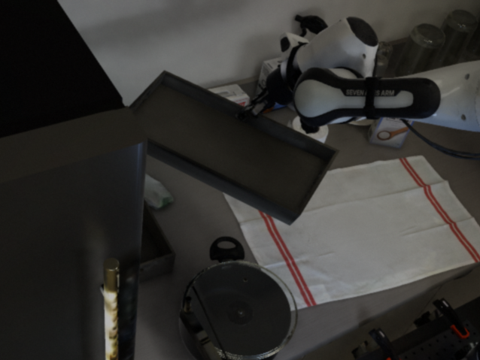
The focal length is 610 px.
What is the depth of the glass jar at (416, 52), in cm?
193.8
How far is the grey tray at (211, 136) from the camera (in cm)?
134.4
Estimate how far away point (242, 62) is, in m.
1.795
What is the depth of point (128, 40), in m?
1.527
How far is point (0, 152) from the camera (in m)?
0.604
